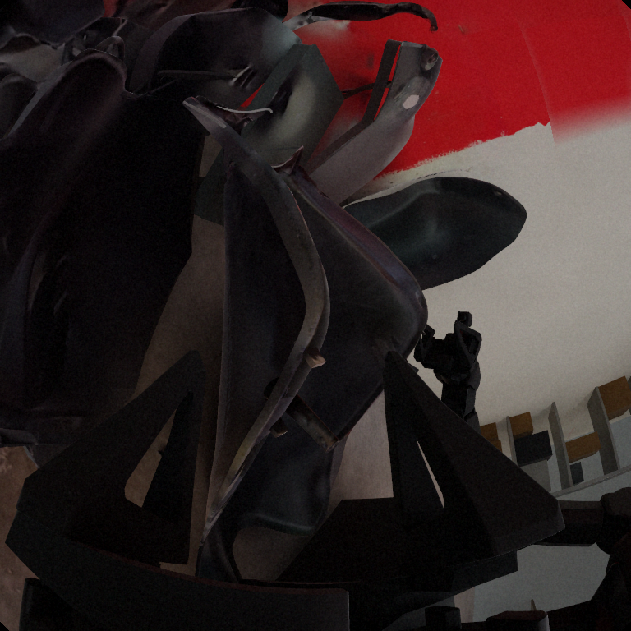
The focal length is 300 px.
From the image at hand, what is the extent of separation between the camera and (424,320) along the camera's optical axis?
45.8 centimetres

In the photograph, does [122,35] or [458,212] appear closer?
[122,35]

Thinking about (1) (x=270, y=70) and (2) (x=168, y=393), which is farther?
(1) (x=270, y=70)

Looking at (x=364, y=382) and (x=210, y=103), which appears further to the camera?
(x=364, y=382)

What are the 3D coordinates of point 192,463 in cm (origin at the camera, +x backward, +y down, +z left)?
(-9.4, 5.3, 4.4)

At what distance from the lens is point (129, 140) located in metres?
0.26

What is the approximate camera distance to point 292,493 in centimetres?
47.2

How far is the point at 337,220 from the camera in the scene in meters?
0.47

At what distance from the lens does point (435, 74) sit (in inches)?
14.76

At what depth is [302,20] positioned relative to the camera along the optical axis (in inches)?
12.03

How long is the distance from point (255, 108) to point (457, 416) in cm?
46.2

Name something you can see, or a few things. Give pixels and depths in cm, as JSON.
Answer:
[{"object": "grey bent panel", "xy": [410, 76], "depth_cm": 33.8}]

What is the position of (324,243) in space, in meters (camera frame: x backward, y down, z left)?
(-0.453, -0.109, -0.014)

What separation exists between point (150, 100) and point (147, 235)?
0.18 metres

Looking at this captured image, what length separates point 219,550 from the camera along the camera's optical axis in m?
0.31

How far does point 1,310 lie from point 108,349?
209mm

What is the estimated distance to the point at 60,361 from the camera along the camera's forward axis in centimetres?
21.7

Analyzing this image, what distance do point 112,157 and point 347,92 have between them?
560mm
